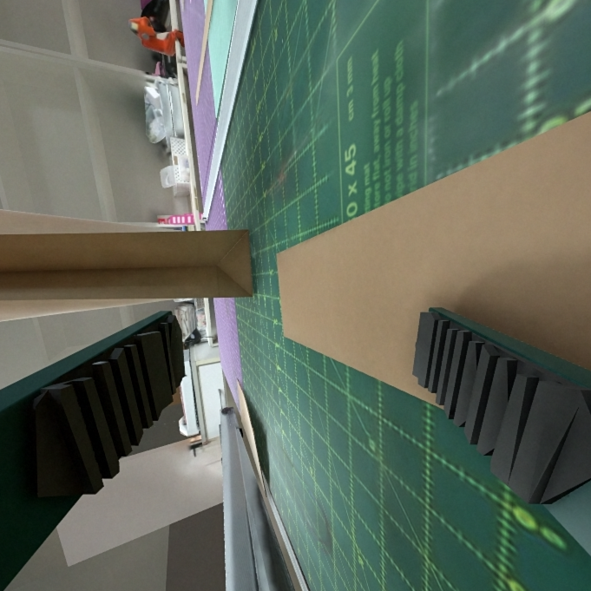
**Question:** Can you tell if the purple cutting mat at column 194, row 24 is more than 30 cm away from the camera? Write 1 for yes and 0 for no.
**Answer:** 1

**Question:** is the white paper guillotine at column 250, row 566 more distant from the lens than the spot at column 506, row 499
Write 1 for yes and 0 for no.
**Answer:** 1

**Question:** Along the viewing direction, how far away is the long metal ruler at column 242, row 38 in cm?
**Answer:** 24.1

